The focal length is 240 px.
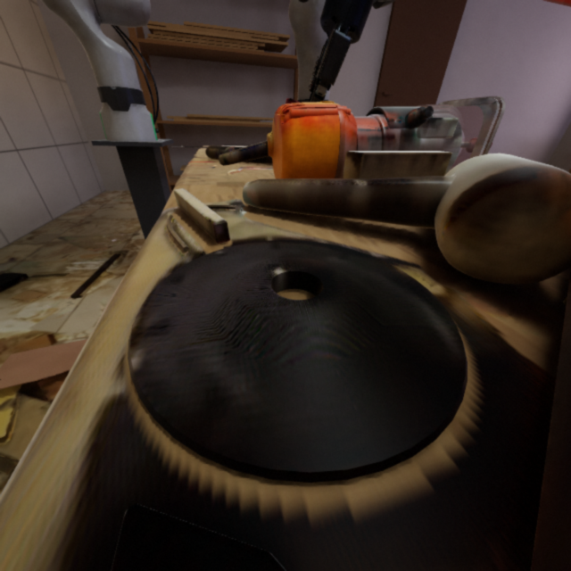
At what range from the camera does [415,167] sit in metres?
0.185

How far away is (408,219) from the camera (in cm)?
13.4

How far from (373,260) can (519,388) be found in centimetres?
6.6

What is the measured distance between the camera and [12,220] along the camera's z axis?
1432mm

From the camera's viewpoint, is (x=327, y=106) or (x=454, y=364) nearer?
(x=454, y=364)

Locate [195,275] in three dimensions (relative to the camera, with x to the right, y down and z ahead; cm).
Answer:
(-3.6, -0.4, 9.6)

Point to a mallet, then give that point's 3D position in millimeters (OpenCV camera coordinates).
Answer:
(510, 241), at (80, -16, 85)

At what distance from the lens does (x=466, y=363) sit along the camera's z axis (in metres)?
0.064

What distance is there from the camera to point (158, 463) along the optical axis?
0.149ft

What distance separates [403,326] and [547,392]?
0.117 feet

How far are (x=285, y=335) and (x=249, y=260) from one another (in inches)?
2.01

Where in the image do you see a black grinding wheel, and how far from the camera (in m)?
[244,397], 0.053 m

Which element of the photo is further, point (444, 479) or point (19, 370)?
point (19, 370)

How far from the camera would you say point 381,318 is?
0.076 m

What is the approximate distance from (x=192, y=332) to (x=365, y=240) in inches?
4.34

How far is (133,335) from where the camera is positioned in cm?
6.8

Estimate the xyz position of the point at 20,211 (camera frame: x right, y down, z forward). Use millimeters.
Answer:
(-1658, -467, 1494)

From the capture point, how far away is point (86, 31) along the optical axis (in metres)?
0.607

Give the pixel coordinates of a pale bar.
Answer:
(216, 226)

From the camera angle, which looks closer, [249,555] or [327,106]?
[249,555]
